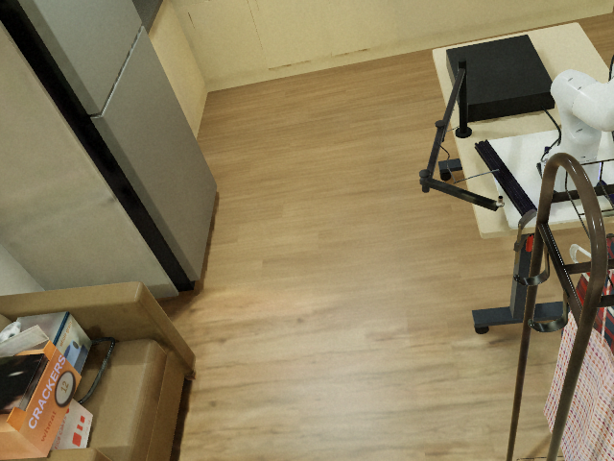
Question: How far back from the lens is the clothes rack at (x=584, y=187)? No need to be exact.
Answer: ~0.7 metres.

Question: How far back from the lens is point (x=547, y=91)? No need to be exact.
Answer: ~2.1 metres.

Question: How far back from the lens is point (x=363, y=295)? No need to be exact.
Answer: ~2.7 metres.

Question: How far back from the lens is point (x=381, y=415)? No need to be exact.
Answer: ~2.3 metres.

